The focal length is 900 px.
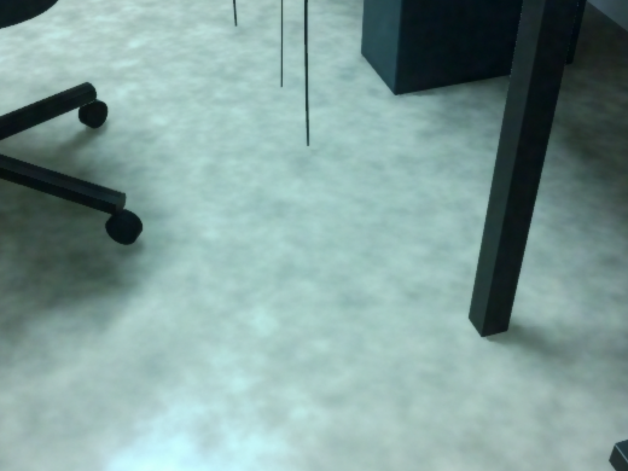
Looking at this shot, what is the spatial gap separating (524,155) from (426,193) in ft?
1.562

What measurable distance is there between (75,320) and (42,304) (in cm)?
6.5

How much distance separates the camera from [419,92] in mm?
1860

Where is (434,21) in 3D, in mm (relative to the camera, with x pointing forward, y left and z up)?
(1763, -235, 419)

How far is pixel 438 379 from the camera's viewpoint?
126.8 centimetres

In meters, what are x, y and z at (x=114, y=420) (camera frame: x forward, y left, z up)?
(1.203, 0.267, -0.248)

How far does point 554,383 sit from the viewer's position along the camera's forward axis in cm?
126.7

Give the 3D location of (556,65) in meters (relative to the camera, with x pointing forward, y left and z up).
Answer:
(1.051, -0.281, 0.197)

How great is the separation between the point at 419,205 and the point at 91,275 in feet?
1.865

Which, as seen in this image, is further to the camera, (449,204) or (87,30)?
(87,30)

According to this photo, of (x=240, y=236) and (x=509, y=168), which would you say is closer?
(x=509, y=168)

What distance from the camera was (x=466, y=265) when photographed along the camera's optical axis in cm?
145.3

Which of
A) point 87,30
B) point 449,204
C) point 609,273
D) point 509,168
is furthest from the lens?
point 87,30

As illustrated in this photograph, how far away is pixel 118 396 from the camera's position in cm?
123.4

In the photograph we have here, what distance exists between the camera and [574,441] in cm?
119.1

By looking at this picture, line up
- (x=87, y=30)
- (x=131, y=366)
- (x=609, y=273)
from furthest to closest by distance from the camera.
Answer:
(x=87, y=30) → (x=609, y=273) → (x=131, y=366)

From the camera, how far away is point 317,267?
144.3 centimetres

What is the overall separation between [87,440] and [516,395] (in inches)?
22.87

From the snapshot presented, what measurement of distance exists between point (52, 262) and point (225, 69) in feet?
2.185

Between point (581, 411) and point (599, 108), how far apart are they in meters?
0.799

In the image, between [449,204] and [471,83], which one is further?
[471,83]

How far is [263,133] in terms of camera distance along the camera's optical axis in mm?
1736

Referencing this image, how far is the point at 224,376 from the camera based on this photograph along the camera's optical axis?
126.6 centimetres
